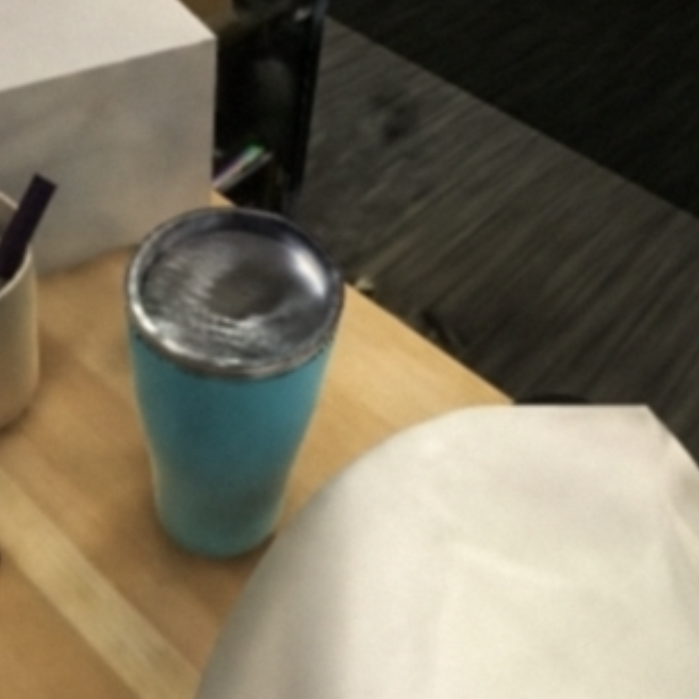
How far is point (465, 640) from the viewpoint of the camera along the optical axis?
0.852 ft

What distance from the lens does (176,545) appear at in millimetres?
416

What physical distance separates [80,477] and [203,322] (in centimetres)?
18.5

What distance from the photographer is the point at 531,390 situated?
184.9 centimetres

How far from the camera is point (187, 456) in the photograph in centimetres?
32.3

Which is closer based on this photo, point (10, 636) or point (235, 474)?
point (235, 474)

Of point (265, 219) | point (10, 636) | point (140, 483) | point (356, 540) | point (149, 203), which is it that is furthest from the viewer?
point (149, 203)

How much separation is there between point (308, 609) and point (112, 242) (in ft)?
1.111

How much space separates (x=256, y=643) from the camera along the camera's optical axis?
28.8 centimetres

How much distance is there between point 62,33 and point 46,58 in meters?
0.028

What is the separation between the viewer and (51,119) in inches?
16.72

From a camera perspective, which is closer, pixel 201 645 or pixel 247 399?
pixel 247 399

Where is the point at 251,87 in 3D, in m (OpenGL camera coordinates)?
(-0.192, 0.509, -1.477)

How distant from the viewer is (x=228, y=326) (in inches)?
11.62

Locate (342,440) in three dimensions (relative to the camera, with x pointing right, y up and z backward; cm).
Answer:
(-0.5, -5.5, -47.4)

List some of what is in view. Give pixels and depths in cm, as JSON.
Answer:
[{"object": "dark purple bar", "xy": [39, 190], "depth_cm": 36.3}, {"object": "teal tumbler", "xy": [215, 467], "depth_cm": 32.7}]

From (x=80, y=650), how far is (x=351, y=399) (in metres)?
0.212

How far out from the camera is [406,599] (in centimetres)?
26.7
